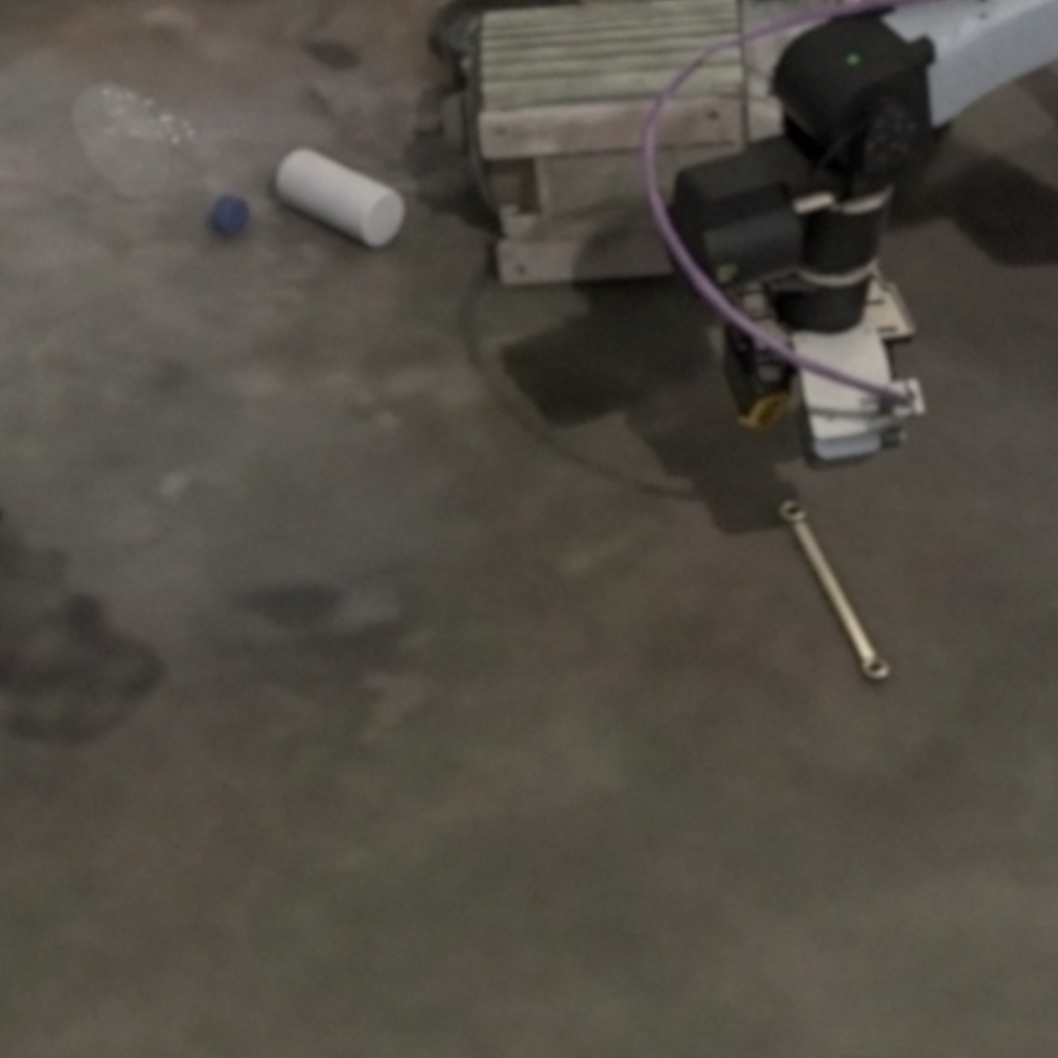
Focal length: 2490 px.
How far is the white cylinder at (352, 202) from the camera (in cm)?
188.1
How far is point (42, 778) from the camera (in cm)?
143.9
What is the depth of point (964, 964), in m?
1.342
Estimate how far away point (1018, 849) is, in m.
1.405
